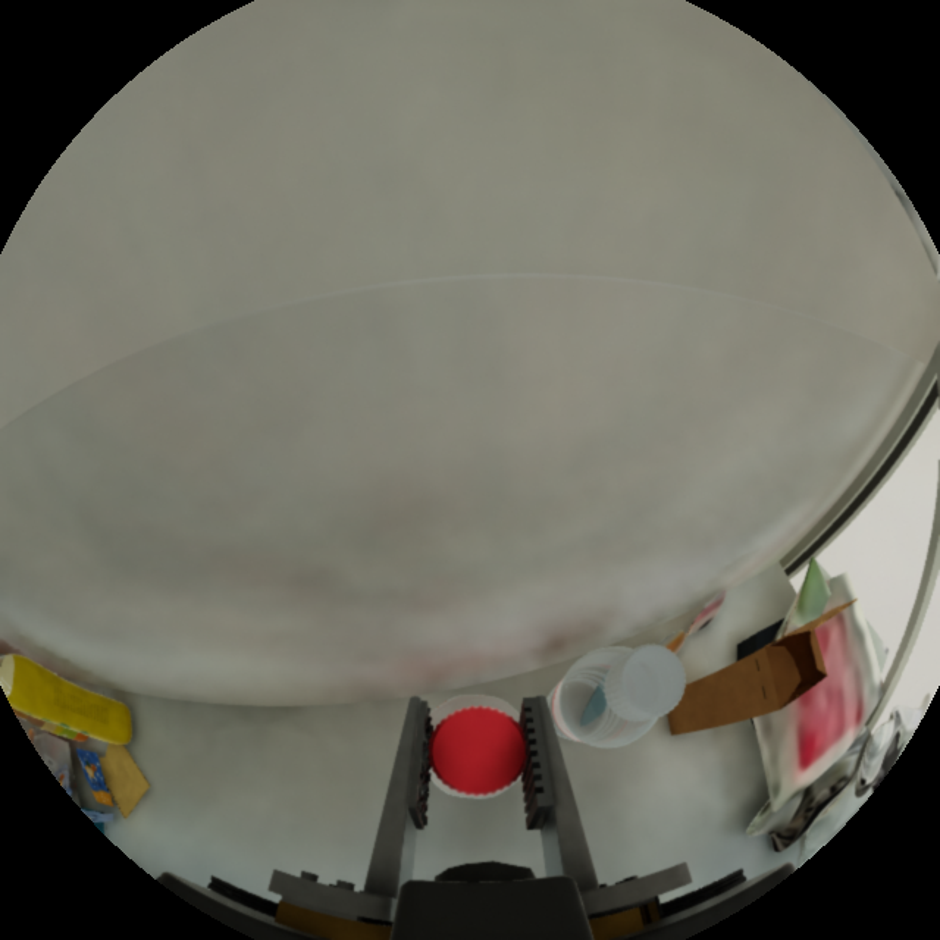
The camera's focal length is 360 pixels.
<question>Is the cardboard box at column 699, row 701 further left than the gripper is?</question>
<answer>No.</answer>
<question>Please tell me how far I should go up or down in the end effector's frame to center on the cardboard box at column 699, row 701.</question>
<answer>Down 14.4 centimetres.</answer>
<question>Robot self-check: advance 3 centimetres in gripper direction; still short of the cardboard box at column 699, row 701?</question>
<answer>Yes.</answer>
